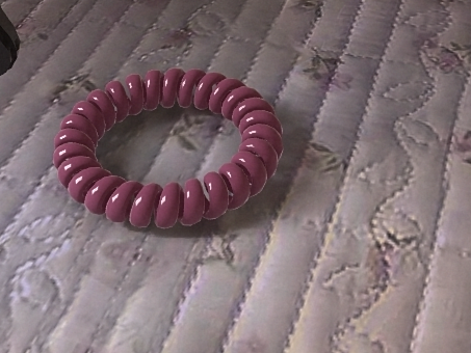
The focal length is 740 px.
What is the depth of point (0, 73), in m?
0.103
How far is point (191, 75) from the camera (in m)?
0.190
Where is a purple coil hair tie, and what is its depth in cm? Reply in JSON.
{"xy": [96, 195], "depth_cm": 16.4}
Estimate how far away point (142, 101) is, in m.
0.190
